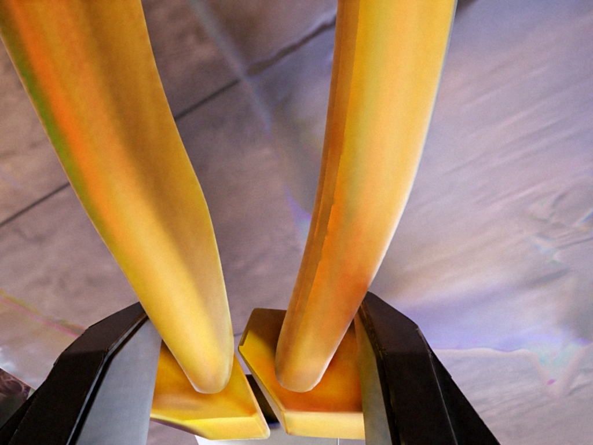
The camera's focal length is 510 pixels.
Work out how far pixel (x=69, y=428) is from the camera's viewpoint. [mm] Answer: About 61 millimetres.
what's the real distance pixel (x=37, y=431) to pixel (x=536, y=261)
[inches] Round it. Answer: About 6 inches.
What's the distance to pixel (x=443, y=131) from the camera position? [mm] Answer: About 138 millimetres.
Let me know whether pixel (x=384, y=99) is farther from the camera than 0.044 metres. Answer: Yes.
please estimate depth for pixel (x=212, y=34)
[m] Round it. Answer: About 0.12 metres.
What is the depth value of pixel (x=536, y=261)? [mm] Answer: About 166 millimetres.
